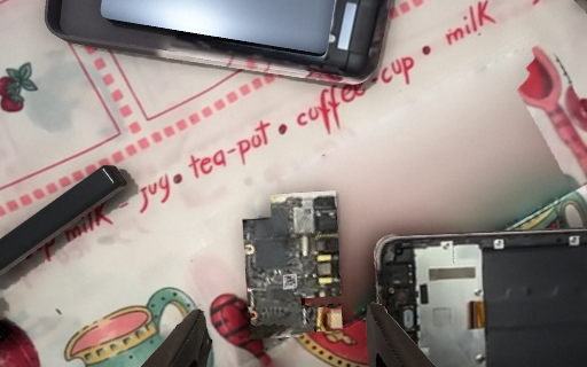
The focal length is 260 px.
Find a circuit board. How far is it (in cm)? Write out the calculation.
Location: (292, 256)
Edge pixels: (288, 192), (296, 337)
Span in pixels = √((296 - 288)² + (337 - 192)²) = 145 px
Actual span ≈ 6.4 cm
Distance = focal length · actual span / span in pixels = 260 · 6.4 / 145 = 11.5 cm
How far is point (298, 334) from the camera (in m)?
0.116
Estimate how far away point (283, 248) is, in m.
0.114
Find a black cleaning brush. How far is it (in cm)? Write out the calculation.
Location: (48, 218)
Edge pixels: (47, 204), (64, 229)
Span in pixels = √((64 - 47)² + (229 - 204)²) = 30 px
Actual span ≈ 1.2 cm
Distance = focal length · actual span / span in pixels = 260 · 1.2 / 30 = 10.4 cm
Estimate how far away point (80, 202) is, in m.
0.107
